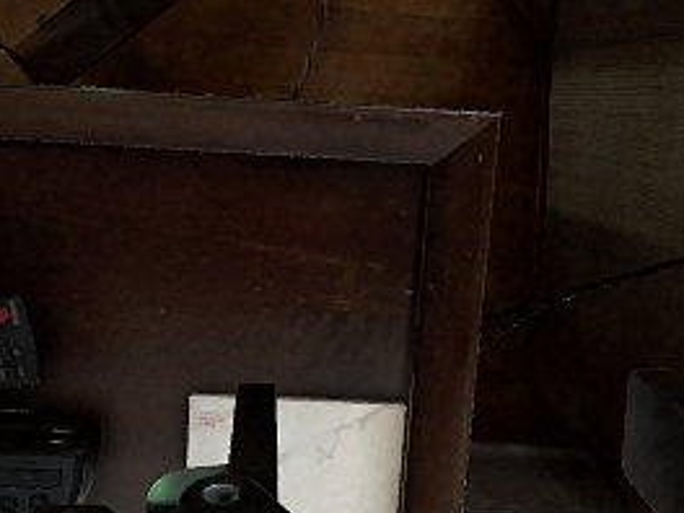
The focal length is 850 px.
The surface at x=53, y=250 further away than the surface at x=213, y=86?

no

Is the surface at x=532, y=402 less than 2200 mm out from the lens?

yes

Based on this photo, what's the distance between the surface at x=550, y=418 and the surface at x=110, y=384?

The Euclidean distance from the surface at x=550, y=418 to the surface at x=110, y=384 measures 886 mm.

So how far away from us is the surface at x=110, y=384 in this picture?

The camera sees the surface at x=110, y=384 at a depth of 477 mm.

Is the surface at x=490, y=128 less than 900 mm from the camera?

yes

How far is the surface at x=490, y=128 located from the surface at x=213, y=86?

The distance of the surface at x=490, y=128 from the surface at x=213, y=86 is about 709 mm.

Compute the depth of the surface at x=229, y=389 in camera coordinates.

From the viewpoint of this photo, the surface at x=229, y=389 is 486 mm away.

